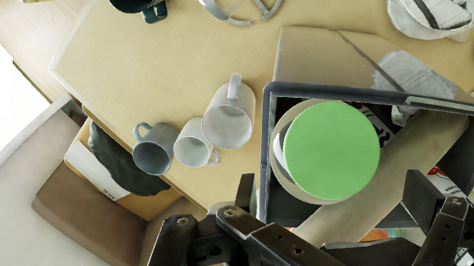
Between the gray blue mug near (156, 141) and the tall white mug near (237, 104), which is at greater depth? gray blue mug
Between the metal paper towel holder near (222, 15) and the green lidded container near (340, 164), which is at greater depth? metal paper towel holder
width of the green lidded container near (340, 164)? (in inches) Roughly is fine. 2
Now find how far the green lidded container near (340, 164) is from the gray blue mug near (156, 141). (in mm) 469
